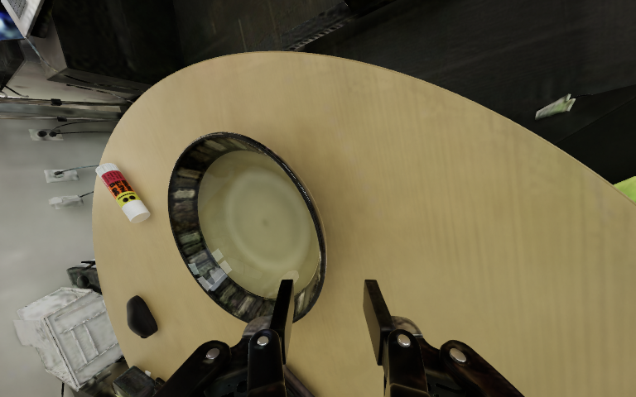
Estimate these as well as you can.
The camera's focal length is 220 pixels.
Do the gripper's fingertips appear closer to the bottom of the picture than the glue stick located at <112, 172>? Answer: Yes
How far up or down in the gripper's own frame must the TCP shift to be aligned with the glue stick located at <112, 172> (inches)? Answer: 1.2 up
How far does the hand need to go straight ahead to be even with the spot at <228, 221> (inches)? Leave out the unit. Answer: 5.8
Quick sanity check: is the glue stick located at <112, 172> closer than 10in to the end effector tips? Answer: No
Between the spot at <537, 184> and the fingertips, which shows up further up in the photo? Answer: The spot at <537, 184>
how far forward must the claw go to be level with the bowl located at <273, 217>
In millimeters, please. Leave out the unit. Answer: 121
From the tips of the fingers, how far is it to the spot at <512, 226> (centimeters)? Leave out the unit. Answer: 14.8
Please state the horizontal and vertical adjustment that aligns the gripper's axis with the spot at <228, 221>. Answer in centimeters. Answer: 12.0 left; 1.2 down
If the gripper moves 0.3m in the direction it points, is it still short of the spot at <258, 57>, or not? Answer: No
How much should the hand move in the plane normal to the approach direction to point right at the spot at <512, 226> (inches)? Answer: 5.5 right; 1.1 up
